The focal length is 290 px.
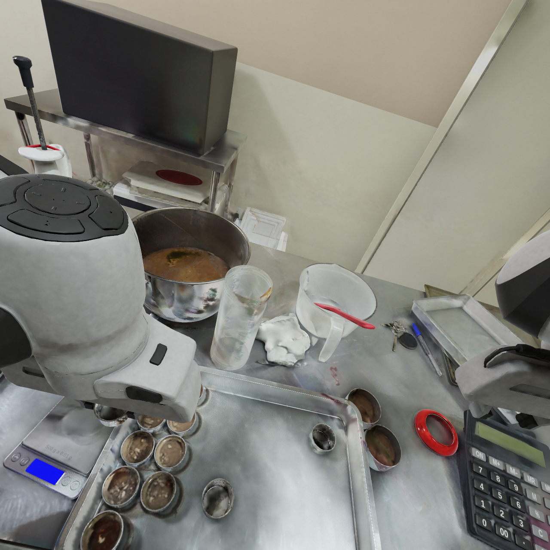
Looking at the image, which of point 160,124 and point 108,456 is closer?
point 108,456

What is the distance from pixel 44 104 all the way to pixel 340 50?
1.42 m

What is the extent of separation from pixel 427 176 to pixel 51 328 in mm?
2009

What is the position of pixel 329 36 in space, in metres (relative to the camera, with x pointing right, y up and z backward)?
(0.265, 1.165, -1.411)

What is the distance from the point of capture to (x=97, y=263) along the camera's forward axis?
17.1 cm

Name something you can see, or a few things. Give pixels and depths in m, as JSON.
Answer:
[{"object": "filled cup", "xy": [172, 458], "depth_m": 0.407}, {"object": "small silver cup", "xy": [322, 444], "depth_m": 0.486}, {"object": "translucent container", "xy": [246, 284], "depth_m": 0.502}, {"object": "white cloth", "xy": [276, 336], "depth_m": 0.603}]

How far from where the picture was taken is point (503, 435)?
1.783 ft

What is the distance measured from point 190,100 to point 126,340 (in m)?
1.25

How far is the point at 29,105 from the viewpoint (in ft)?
4.13

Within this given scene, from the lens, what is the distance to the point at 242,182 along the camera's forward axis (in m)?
1.93

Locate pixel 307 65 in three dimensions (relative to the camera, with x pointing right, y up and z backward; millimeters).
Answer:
(168, 1081, -1495)

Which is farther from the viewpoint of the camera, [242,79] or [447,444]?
[242,79]

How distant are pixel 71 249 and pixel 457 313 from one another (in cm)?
96.1

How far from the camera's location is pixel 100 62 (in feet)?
3.75

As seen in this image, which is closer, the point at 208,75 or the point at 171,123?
the point at 208,75

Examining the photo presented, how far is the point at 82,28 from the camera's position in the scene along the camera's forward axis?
1081 mm

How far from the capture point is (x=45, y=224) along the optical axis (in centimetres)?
15.4

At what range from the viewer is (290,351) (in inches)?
23.05
